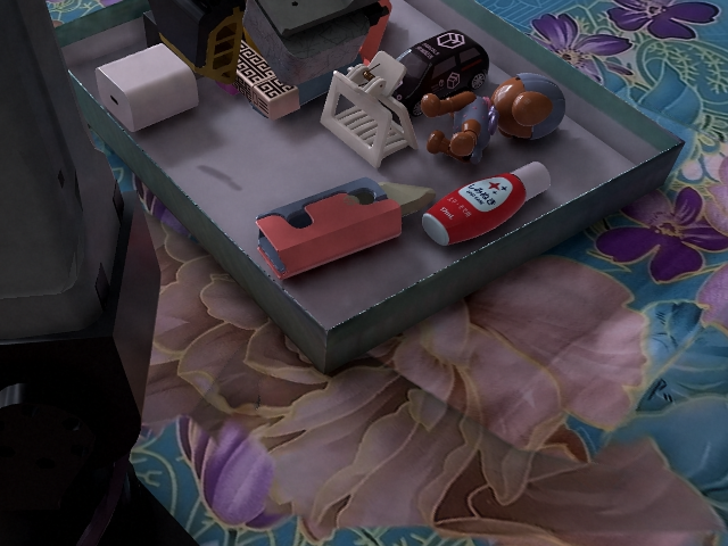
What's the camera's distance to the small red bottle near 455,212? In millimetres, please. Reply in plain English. Along the camera's viewing axis, the small red bottle near 455,212 is 604 mm out.
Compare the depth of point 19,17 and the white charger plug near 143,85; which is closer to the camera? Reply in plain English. Comparing point 19,17 and the white charger plug near 143,85, the smaller distance from the camera belongs to point 19,17.
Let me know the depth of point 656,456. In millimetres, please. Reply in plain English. Along the camera's viewing axis, point 656,456 is 514 mm out.
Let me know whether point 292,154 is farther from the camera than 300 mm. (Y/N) Y.
